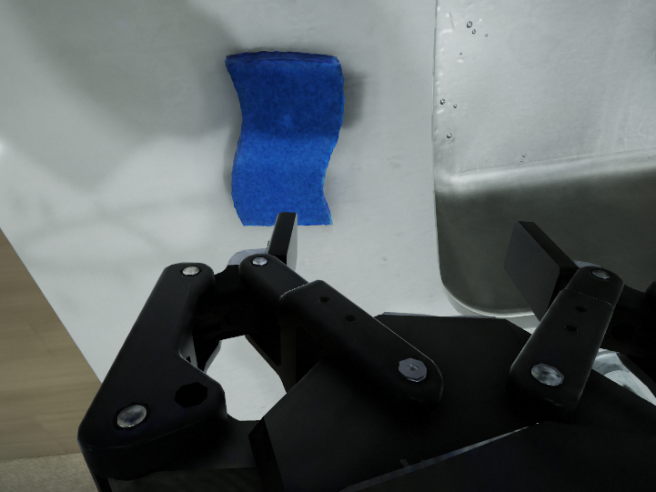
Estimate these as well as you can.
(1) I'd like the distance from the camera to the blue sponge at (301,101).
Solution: 0.251 m
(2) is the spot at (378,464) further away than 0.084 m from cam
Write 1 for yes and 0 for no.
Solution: 0
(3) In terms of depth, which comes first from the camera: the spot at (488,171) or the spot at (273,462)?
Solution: The spot at (273,462)
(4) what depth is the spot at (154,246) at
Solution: 0.335 m
